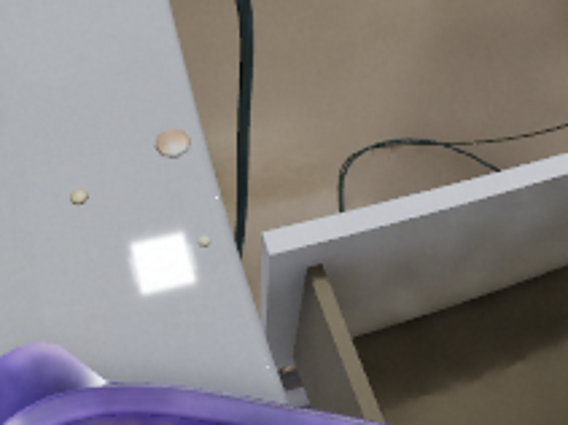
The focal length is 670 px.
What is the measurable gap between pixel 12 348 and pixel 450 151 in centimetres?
128.3

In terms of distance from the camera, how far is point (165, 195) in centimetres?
20.0

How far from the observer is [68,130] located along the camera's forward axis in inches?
8.25

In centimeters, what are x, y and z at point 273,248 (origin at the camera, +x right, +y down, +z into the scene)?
(-0.8, 2.5, 47.0)

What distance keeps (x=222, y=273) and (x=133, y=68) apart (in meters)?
0.083

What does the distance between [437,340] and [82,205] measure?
56.3 centimetres

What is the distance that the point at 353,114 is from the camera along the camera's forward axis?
141.1cm

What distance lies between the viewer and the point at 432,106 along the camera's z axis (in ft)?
4.704

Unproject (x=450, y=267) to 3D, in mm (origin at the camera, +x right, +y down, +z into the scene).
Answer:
(154, 53, 609)

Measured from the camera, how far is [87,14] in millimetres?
237

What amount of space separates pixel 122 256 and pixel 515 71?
1.487 meters

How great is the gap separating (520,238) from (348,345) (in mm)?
233

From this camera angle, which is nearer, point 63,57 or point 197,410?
point 197,410

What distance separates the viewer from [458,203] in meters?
0.496

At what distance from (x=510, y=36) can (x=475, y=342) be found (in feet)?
3.645

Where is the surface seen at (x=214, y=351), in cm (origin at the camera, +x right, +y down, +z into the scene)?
(-1.9, 3.7, 17.6)

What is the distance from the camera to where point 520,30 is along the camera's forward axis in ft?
5.187

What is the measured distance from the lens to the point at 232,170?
4.338ft

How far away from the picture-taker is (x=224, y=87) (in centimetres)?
143.1
